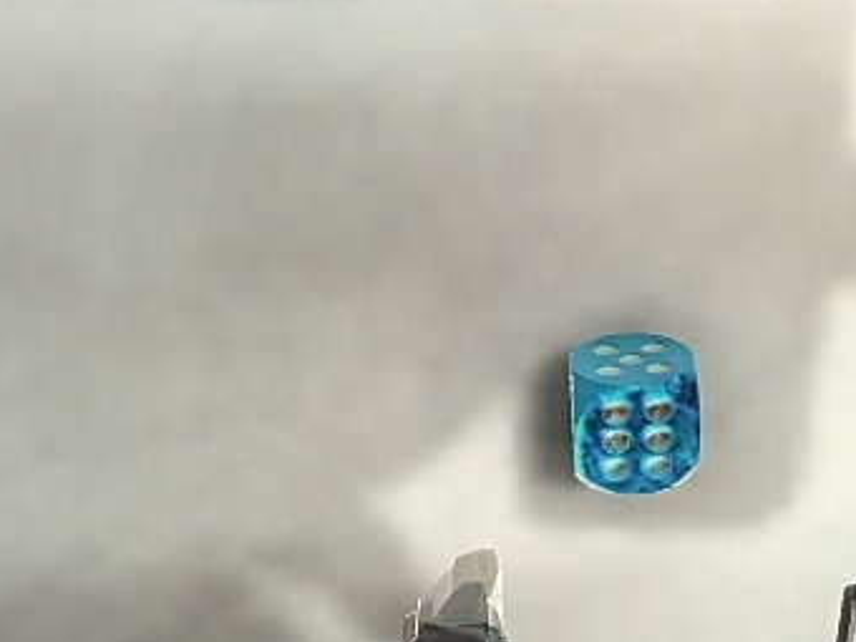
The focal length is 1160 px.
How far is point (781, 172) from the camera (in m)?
0.11
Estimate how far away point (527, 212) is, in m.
0.11
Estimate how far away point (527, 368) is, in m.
0.12
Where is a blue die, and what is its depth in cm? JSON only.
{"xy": [658, 444], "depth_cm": 11.2}
